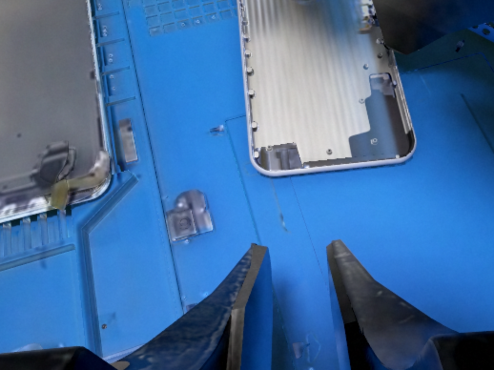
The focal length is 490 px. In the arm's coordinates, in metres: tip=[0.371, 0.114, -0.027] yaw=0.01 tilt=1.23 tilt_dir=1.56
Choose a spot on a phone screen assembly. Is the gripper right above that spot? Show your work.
Phone screen assembly: pixel (28, 55)
Going straight down, the gripper lands at: (292, 286)
Gap right in the picture: about -0.122 m
Gap up in the picture: about 0.112 m
Picture right, in the arm's axes = (cos(yaw), sin(yaw)) = (cos(0.01), sin(0.01)) = (1.000, 0.010)
Picture up, in the arm's axes = (-sin(yaw), cos(yaw)) = (-0.010, 1.000)
Move = gap right * picture right + gap up * picture up = -0.122 * (1.000, 0.010) + 0.112 * (-0.010, 1.000) = (-0.123, 0.111) m
Target = tip + move = (0.371, 0.114) + (-0.123, 0.111) = (0.248, 0.225) m
Distance to move = sqrt((-0.123)^2 + 0.111^2) = 0.166 m
Lined up (within 0.02 m)? 0.166 >= 0.02, so no
